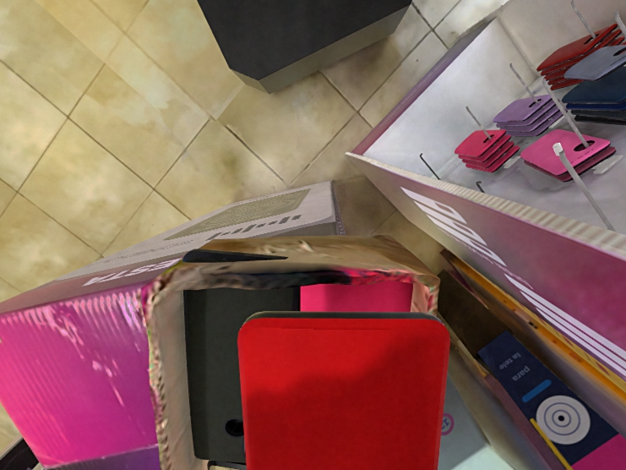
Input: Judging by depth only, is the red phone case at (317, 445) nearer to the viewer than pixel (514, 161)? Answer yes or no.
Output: yes
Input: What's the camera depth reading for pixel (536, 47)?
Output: about 0.852 m
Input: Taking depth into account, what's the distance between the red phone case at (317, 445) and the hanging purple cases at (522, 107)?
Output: about 0.843 m
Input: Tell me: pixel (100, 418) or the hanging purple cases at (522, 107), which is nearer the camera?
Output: pixel (100, 418)
